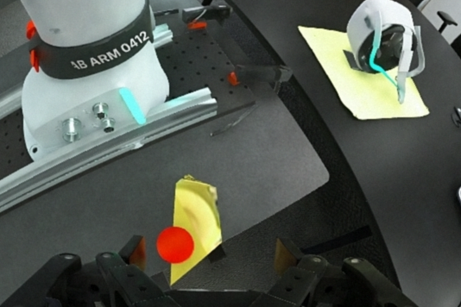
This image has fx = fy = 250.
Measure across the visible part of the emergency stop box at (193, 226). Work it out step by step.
Physical span ≈ 9.6 cm
Edge pixels: (176, 280), (208, 184)
Span in the image = √((208 - 176)² + (280 - 184)²) = 101 px
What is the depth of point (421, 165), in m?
0.482
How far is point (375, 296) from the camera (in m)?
0.069
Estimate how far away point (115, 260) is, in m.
0.100
